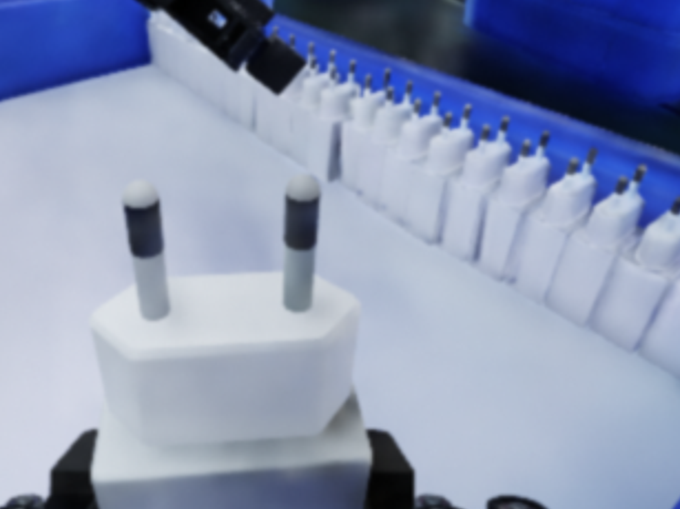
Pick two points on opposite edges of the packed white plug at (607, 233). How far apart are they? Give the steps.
Actual size: about 8.5 cm
Endpoints: (558, 313), (646, 171)
Apparent size = sqrt((646 - 558)^2 + (313 - 171)^2) = 167 px
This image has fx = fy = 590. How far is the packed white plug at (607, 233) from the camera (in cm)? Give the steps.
Distance from the camera = focal length * actual size / apparent size = 590 * 8.5 / 167 = 30.0 cm
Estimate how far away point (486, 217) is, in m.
0.330
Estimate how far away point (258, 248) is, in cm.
36.6
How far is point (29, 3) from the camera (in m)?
0.537
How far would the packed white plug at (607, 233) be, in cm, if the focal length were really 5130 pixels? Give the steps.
Distance from the camera = focal length * actual size / apparent size = 5130 * 8.5 / 167 = 261.1 cm
